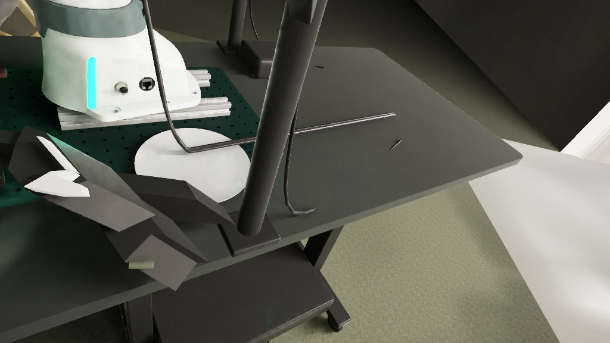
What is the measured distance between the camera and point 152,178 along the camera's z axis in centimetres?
40.7

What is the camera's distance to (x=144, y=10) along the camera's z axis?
427 mm

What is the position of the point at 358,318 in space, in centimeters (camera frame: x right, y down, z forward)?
(22.8, 63.1, 144.7)

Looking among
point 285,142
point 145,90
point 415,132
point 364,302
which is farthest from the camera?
point 364,302

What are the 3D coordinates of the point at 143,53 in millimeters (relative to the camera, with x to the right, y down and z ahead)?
(-230, -168, 481)

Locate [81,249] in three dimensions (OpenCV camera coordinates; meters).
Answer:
(-0.253, 0.088, 0.384)

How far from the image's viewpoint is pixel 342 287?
1.540 m

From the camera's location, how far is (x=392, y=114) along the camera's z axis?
80.6 cm

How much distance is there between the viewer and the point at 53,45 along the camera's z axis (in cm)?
43.8

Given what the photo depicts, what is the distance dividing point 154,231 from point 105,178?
0.076 metres

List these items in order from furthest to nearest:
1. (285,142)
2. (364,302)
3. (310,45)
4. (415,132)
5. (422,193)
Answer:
1. (364,302)
2. (415,132)
3. (422,193)
4. (285,142)
5. (310,45)

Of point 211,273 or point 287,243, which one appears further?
point 211,273

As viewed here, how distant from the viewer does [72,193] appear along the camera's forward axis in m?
0.297

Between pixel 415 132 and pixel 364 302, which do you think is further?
pixel 364 302

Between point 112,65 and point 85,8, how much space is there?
0.240 feet

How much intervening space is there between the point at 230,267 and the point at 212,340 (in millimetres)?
263

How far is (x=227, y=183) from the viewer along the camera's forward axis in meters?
0.501

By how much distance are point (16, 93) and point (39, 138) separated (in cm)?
28.6

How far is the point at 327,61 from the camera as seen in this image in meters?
1.002

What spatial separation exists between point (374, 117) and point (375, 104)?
117mm

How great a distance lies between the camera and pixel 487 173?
795 mm

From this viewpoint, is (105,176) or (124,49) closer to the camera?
(105,176)

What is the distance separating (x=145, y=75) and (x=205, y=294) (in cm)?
86.3
